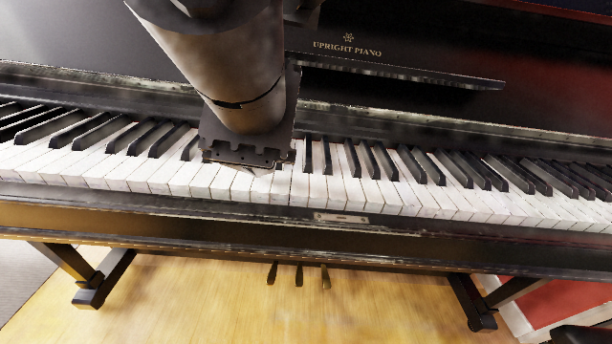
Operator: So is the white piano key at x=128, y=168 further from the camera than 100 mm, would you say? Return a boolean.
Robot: true
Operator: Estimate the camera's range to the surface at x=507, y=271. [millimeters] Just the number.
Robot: 291
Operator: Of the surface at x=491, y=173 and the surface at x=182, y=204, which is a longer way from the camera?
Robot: surface at x=491, y=173
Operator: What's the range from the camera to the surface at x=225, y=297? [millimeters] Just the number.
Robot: 820
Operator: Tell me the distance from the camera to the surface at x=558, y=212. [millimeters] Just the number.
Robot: 279
